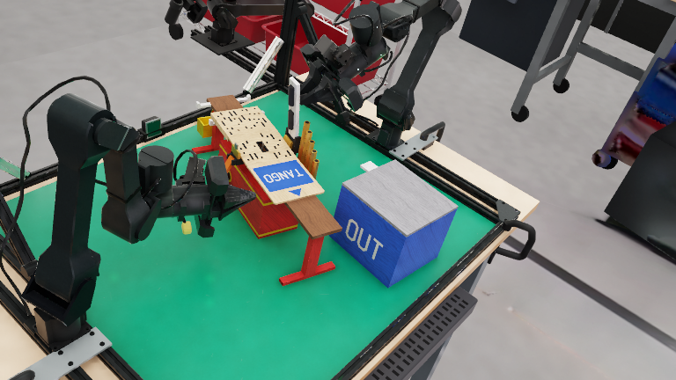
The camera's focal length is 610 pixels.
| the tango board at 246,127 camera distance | 50.8 inches |
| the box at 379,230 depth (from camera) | 46.5 inches |
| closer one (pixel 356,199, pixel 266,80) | pixel 356,199 |
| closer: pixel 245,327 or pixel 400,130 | pixel 245,327 |
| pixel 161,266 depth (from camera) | 45.3 inches |
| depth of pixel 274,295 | 45.3 inches |
